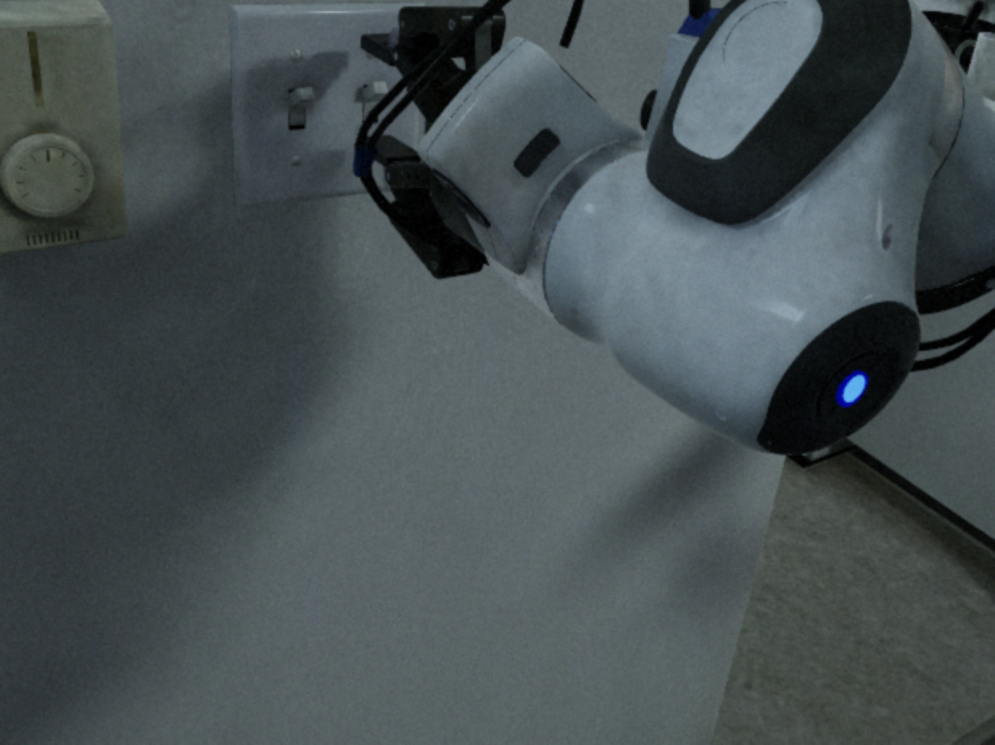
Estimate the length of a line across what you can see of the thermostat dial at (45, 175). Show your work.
Real size ~ 3.9 cm
Edges: (45, 133), (45, 216)
Size in the image = 216 - 133 = 83 px
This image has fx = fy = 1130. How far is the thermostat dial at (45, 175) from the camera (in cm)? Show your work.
Depth = focal length * real size / size in the image = 1130 * 3.9 / 83 = 53.1 cm
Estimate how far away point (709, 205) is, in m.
0.407
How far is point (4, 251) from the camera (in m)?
0.537
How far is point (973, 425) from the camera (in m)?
2.328
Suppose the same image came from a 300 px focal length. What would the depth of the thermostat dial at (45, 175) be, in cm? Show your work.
Depth = focal length * real size / size in the image = 300 * 3.9 / 83 = 14.1 cm
